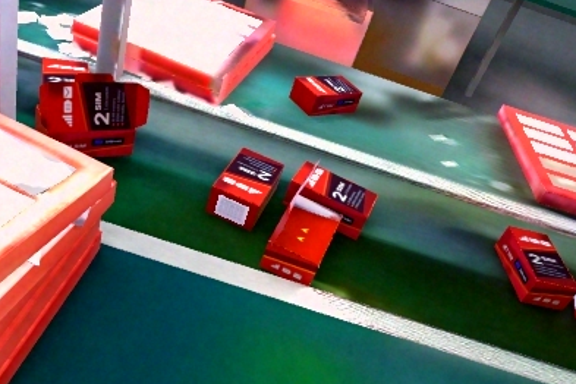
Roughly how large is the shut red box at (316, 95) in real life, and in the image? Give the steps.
Actual size ~ 16.7 cm
Edge pixels: (289, 96), (361, 94)
Size in pixels = sqrt((361 - 289)**2 + (96 - 94)**2) = 72 px
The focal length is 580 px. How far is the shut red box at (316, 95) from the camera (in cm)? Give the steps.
Distance = focal length * actual size / size in pixels = 580 * 16.7 / 72 = 134.5 cm
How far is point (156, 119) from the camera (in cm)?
110.3
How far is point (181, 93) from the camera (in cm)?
118.8
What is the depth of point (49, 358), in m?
0.642
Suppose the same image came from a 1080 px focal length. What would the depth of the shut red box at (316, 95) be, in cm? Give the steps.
Distance = focal length * actual size / size in pixels = 1080 * 16.7 / 72 = 250.5 cm
